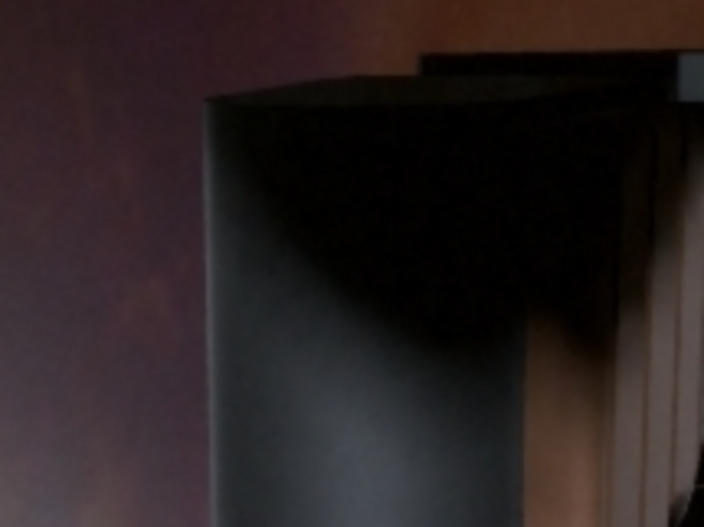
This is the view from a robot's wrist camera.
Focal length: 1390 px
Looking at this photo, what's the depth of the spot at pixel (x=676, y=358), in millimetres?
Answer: The spot at pixel (x=676, y=358) sits 56 millimetres from the camera.
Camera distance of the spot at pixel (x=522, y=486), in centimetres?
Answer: Seen from the camera, the spot at pixel (x=522, y=486) lies at a depth of 4.8 centimetres.
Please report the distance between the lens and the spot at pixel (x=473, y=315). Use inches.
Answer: From the viewpoint of this photo, the spot at pixel (x=473, y=315) is 1.8 inches away.
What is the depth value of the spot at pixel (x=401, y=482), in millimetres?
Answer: From the lens, the spot at pixel (x=401, y=482) is about 45 millimetres away.
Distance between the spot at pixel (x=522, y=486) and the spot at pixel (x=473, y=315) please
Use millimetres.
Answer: The Euclidean distance from the spot at pixel (x=522, y=486) to the spot at pixel (x=473, y=315) measures 7 millimetres.
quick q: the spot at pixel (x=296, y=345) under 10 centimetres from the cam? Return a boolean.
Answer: True
